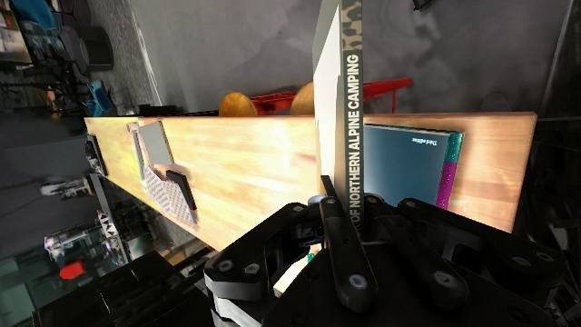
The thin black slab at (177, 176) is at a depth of 105.6 cm.
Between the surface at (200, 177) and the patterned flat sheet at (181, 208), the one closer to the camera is the surface at (200, 177).
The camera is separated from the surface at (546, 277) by 7.6 cm.
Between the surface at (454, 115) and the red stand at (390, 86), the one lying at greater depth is the red stand at (390, 86).
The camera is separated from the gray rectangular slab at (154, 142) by 113.9 cm.
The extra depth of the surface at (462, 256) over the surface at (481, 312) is 4.3 cm.
